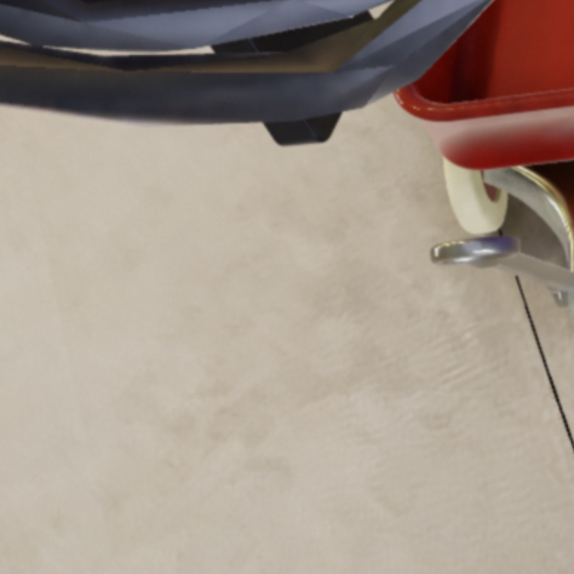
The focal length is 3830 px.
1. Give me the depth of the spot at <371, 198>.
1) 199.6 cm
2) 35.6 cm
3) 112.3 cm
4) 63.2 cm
4
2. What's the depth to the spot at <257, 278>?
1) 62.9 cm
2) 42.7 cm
1
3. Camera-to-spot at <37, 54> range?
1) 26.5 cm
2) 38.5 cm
1
